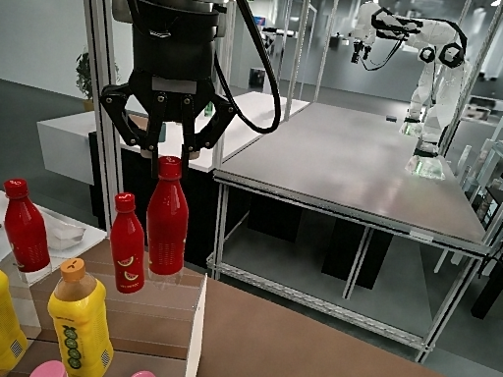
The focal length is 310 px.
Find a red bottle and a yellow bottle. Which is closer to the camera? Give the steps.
Red bottle: at (167, 169), depth ≈ 35.4 cm
Yellow bottle: at (83, 299), depth ≈ 41.5 cm
Comparison: 35.4 < 41.5
Answer: red bottle
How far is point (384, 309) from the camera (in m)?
1.634
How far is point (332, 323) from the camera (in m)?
1.674
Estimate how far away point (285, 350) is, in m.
0.687
